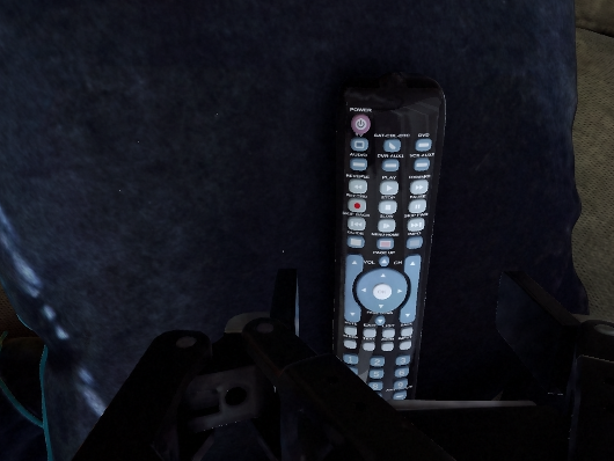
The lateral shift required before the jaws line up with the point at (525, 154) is four inches to the right.
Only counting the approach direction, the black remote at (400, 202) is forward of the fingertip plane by two inches.
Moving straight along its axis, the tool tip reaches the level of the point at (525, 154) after five inches.
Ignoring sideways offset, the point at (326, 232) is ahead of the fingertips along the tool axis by three inches.
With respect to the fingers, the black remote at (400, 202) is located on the right.
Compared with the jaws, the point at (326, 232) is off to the left.
